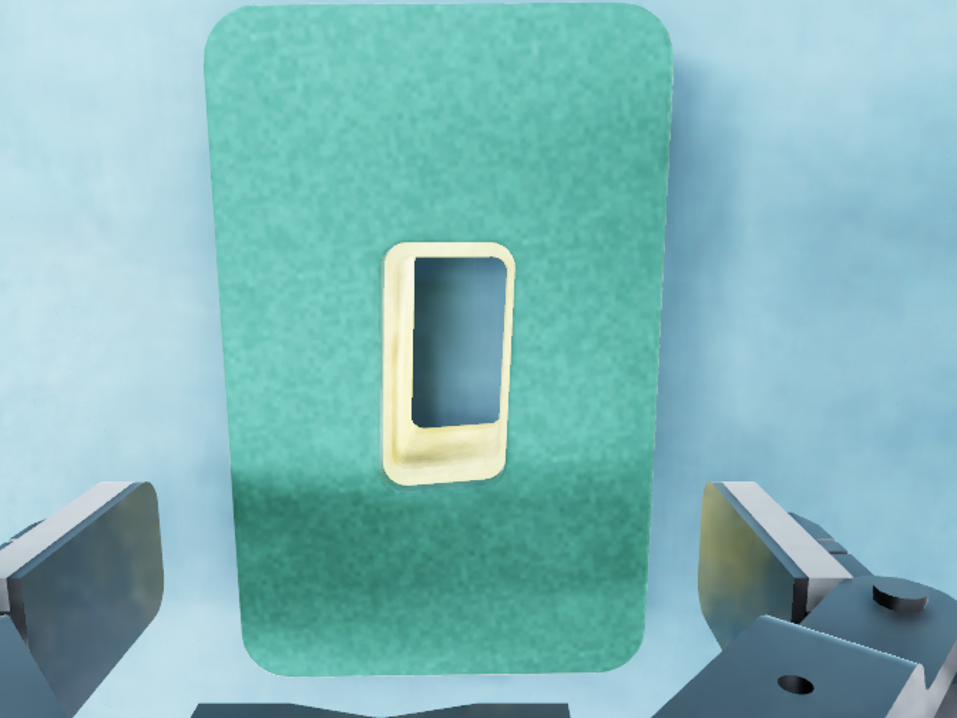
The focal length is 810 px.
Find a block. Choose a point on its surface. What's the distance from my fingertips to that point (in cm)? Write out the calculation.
Where the fingertips would meet: pixel (432, 526), depth ≈ 13.3 cm
Block: pixel (568, 121), depth ≈ 12.3 cm
Ahead = object depth − fingertip depth = 12.3 − 13.3 = -1.0 cm
Right of the fingertips ≈ 2.2 cm
Down from the fingertips ≈ -6.4 cm
Distance = √(ahead² + right² + down²) = √((-1.0)² + 2.2² + (-6.4)²) = 6.8 cm
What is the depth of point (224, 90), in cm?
12.2
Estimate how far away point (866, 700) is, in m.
0.06
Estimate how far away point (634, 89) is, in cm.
12.3
